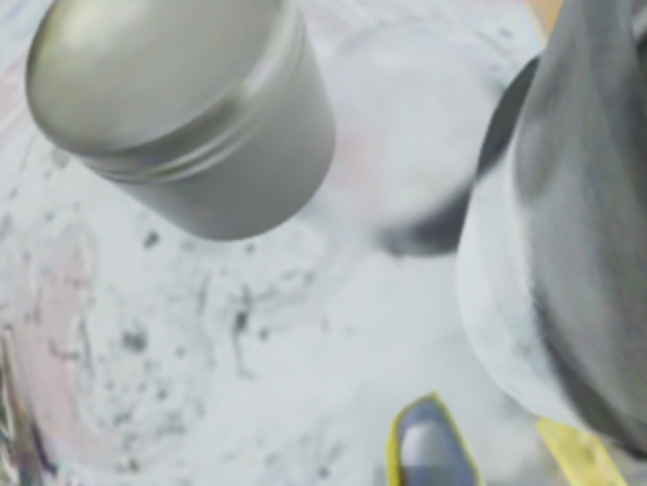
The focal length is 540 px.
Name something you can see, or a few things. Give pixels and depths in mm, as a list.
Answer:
- grey piston [135,88]: 91 mm
- yellow strip [599,484]: 113 mm

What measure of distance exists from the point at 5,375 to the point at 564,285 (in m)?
0.158

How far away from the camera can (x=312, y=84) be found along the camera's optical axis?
11.6cm

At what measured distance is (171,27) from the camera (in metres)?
0.092

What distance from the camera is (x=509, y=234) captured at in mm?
71

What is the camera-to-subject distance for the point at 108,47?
9.4 cm

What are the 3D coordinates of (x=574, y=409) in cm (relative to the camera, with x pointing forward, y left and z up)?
(6.7, -3.5, -2.3)

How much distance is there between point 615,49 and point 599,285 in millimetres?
21

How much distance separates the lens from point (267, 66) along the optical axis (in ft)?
0.304

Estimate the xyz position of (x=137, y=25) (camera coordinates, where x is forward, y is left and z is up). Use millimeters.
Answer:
(93, 35, 41)

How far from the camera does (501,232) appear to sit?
7.3cm

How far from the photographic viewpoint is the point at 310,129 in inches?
4.84

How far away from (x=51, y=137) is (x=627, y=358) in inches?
3.91

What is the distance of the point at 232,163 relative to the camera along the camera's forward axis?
0.106m
